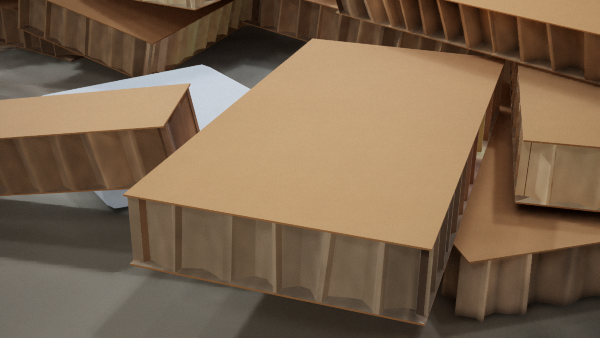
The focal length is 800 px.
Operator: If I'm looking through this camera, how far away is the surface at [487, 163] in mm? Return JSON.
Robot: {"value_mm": 326}
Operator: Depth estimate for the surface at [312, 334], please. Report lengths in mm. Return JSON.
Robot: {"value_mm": 264}
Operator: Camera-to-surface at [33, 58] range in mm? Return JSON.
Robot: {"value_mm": 531}
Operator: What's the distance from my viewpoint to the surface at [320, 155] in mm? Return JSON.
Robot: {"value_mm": 269}
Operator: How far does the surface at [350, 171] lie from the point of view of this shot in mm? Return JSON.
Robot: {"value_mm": 258}
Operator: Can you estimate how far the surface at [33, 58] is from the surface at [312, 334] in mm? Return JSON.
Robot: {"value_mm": 345}
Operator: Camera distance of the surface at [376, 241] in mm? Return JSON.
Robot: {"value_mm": 222}
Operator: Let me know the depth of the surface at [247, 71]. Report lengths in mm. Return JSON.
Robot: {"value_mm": 509}
